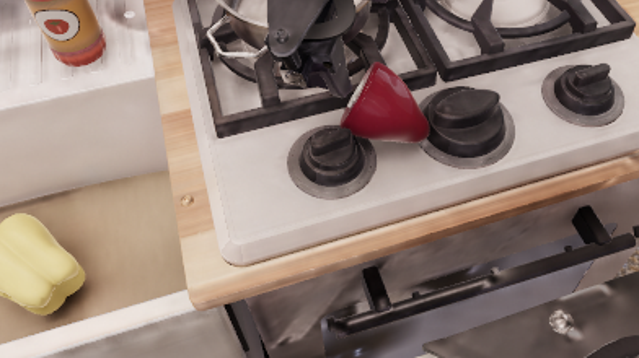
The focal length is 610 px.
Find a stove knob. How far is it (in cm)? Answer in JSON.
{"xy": [470, 126], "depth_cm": 33.7}
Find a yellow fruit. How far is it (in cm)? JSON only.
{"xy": [23, 272], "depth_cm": 36.2}
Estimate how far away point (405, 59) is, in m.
0.386
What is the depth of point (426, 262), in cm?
38.6
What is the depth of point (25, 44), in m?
0.406
